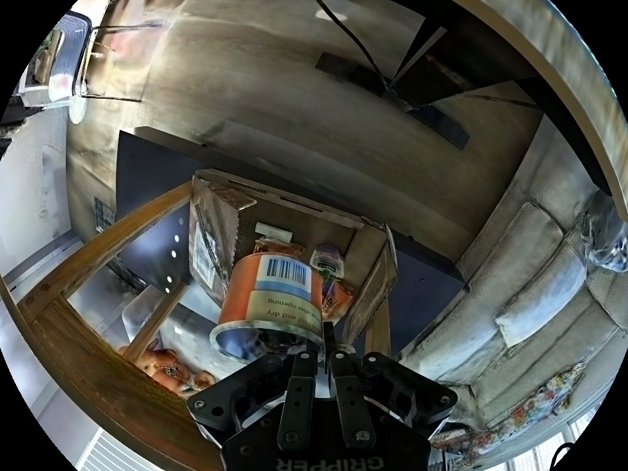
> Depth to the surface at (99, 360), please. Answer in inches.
6 inches.
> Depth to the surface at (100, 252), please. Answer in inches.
9 inches.
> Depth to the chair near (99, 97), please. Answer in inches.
24 inches.
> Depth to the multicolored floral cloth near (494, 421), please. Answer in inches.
25 inches.
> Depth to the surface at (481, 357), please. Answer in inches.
33 inches.
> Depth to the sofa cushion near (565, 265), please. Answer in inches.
18 inches.
